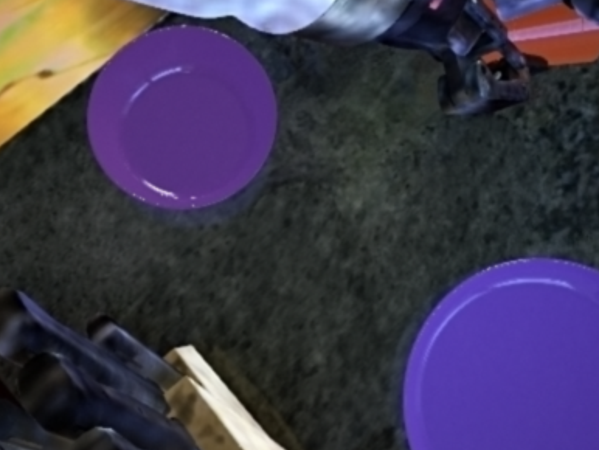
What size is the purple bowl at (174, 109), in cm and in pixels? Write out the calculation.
True size ~ 12.0 cm
Edges: (87, 117), (276, 117)
Size in pixels = 276 - 87 = 189 px
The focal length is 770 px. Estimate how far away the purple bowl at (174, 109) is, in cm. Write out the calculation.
Depth = focal length * true size / size in pixels = 770 * 12.0 / 189 = 48.9 cm
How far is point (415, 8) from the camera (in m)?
0.373
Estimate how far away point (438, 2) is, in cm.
37.9
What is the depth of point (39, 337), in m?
0.217
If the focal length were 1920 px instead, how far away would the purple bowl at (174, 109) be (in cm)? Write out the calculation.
Depth = focal length * true size / size in pixels = 1920 * 12.0 / 189 = 121.9 cm
